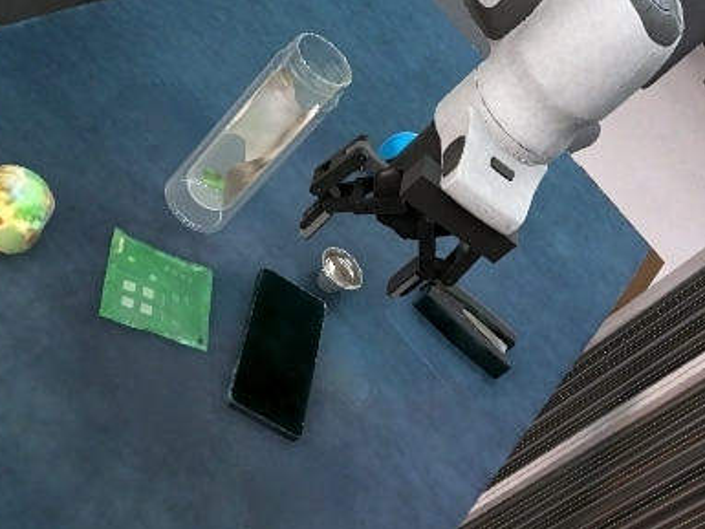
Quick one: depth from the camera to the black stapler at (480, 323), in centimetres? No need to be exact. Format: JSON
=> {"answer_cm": 114}
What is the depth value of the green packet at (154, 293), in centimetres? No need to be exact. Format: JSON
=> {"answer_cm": 90}
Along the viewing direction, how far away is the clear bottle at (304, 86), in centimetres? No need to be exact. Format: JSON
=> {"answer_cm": 87}
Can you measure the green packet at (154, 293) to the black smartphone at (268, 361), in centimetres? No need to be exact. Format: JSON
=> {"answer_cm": 11}
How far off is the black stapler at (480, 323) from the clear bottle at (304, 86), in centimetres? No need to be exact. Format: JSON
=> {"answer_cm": 37}
